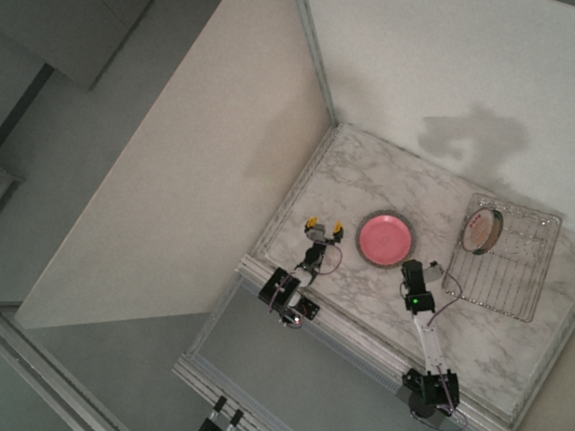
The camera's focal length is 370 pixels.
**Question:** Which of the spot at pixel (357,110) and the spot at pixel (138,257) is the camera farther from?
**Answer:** The spot at pixel (357,110), I'd say.

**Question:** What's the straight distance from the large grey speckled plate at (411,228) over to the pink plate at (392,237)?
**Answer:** Somewhere around 0.08 m.

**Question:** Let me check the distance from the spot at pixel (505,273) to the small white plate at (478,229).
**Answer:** Roughly 0.21 m.

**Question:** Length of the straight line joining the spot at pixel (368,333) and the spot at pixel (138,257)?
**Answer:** My estimate is 0.95 m.

